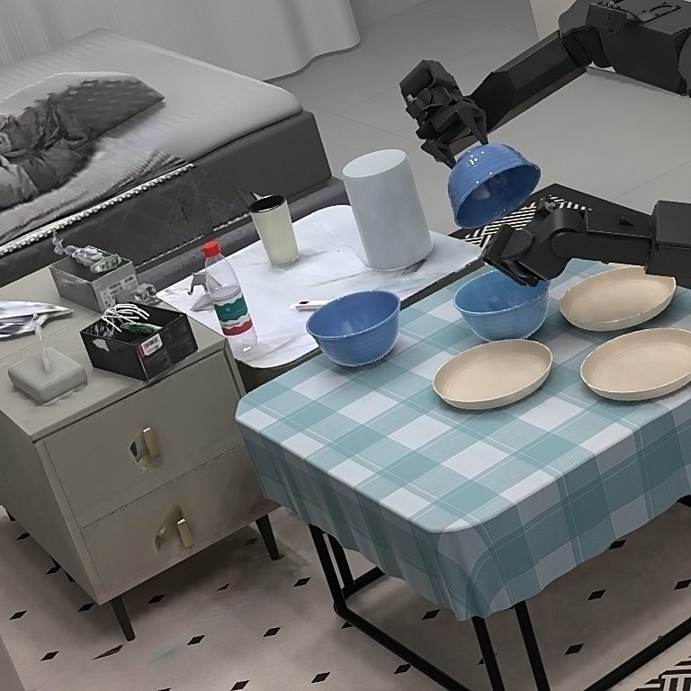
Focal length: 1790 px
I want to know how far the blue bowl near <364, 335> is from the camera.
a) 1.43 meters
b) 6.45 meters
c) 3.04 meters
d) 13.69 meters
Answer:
c) 3.04 meters
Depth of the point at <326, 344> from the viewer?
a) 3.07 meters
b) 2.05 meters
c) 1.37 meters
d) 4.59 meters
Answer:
a) 3.07 meters
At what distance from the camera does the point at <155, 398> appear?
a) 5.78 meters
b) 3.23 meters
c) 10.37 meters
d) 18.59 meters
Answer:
b) 3.23 meters
